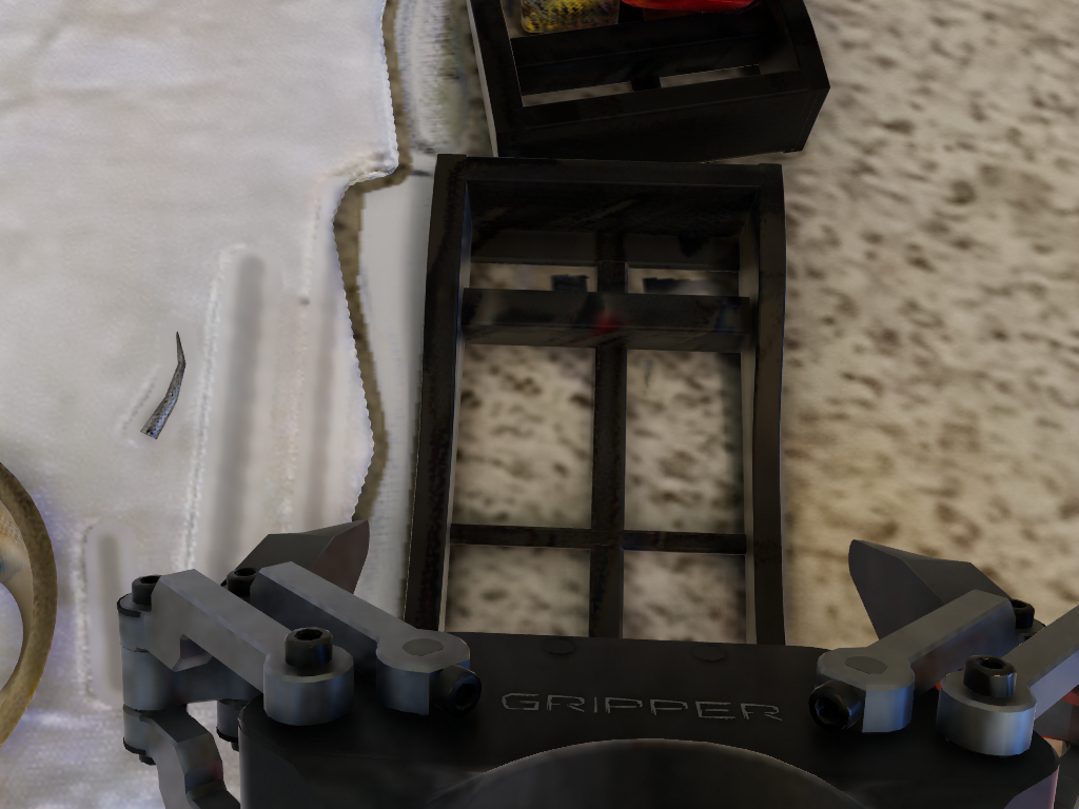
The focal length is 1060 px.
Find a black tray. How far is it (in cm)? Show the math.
Pixel: (495, 222)
Endpoints: (421, 390), (780, 404)
Size in pixels = sqrt((780 - 421)^2 + (404 - 390)^2) = 359 px
True size ≈ 8.6 cm
Distance = focal length * true size / size in pixels = 1060 * 8.6 / 359 = 25.4 cm
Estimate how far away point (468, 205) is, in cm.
26.7
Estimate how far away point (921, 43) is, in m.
0.306
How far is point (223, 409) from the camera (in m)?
0.265
